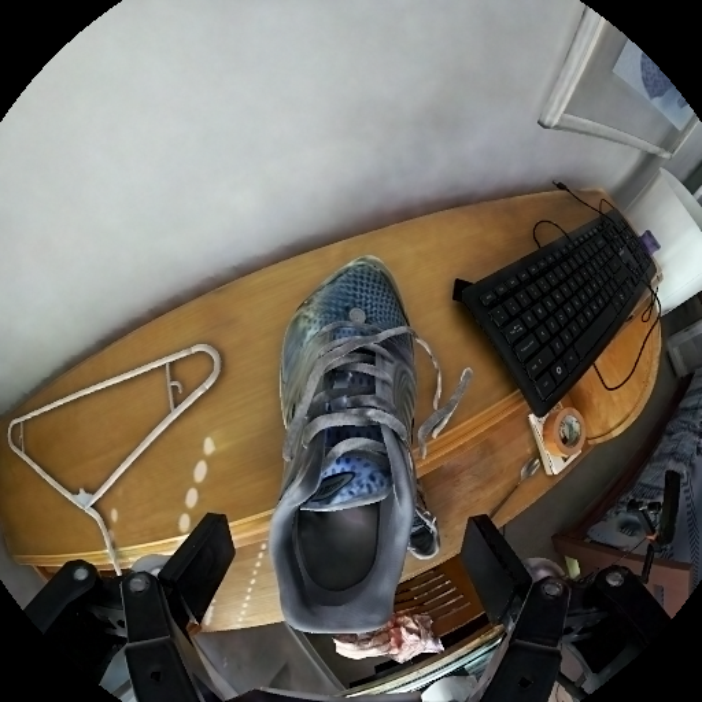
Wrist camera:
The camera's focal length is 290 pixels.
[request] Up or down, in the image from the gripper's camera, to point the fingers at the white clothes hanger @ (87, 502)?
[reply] Down
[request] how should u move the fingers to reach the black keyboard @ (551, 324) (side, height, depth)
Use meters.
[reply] Right 0.20 m / up 0.08 m / forward 0.14 m
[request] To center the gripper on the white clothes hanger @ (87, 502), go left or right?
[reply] Left
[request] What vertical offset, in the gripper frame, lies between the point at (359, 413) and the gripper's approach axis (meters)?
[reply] Up 0.04 m
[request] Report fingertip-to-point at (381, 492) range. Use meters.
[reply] About 0.02 m
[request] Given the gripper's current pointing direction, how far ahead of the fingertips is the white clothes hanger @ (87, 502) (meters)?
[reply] About 0.08 m
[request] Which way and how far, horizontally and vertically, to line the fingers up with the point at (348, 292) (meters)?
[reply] Right 0.00 m / up 0.10 m
